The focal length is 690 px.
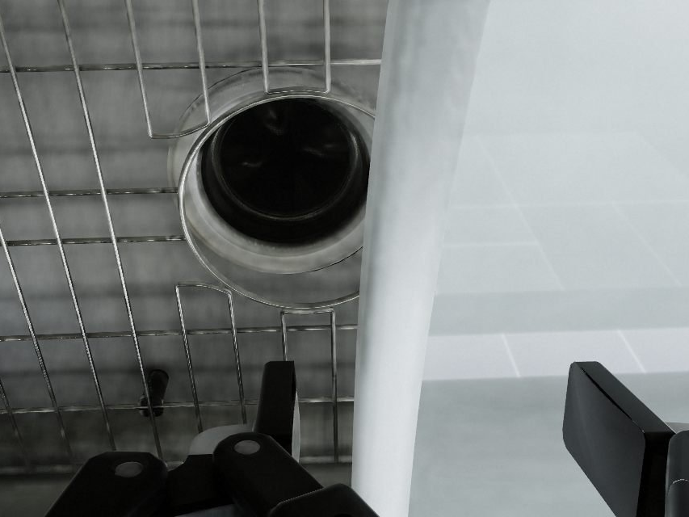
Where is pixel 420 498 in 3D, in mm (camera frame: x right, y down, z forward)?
(41, 130, 379)

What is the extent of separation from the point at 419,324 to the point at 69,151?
25.9 centimetres

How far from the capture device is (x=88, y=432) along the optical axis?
0.441 metres

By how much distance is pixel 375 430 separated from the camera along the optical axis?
16.4cm

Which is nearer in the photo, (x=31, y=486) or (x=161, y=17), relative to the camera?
(x=161, y=17)

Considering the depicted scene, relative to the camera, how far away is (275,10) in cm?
31.3

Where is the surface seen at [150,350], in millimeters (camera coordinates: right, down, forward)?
(-116, 55, 415)

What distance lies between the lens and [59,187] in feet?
1.169

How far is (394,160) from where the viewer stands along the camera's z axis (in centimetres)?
12.8

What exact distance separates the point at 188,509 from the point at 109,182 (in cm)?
27.8

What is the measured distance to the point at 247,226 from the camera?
38.8cm

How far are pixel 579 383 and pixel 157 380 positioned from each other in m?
0.308

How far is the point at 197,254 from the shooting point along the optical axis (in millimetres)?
349

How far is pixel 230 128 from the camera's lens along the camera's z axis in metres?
0.369

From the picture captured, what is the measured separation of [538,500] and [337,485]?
0.332 metres

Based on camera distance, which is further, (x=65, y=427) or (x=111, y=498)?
(x=65, y=427)

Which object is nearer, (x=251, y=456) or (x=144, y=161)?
(x=251, y=456)
